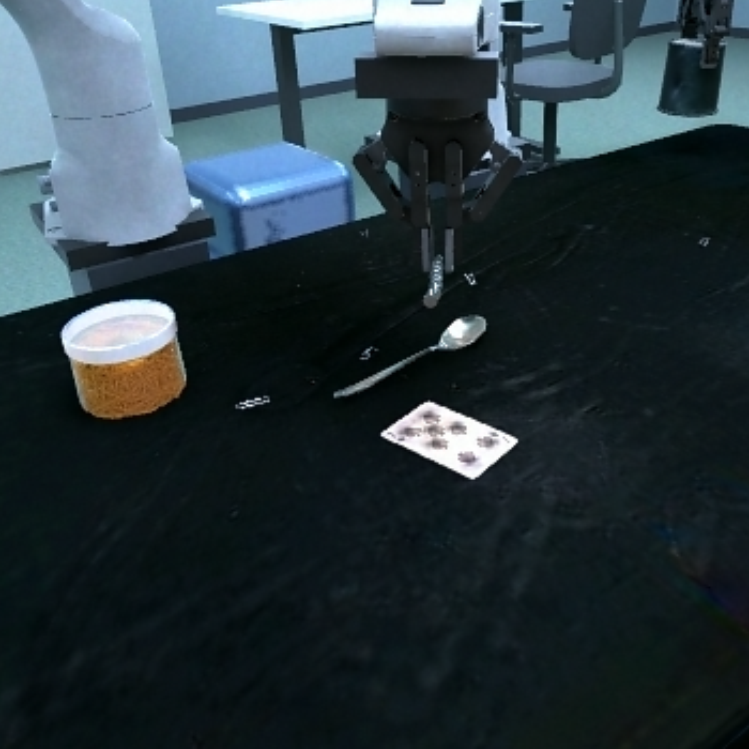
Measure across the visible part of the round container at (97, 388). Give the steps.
Physical size ≈ 8.1 cm
Edge pixels: (77, 391), (183, 369)
Apparent size = √((183 - 77)² + (391 - 369)²) = 108 px
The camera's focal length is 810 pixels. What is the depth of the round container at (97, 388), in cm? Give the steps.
Depth = focal length · physical size / apparent size = 810 · 8.1 / 108 = 60.8 cm
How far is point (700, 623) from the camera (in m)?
0.427
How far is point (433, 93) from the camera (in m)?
0.511
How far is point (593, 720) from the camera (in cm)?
37.8
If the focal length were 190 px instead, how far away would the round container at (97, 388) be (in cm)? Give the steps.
Depth = focal length · physical size / apparent size = 190 · 8.1 / 108 = 14.2 cm
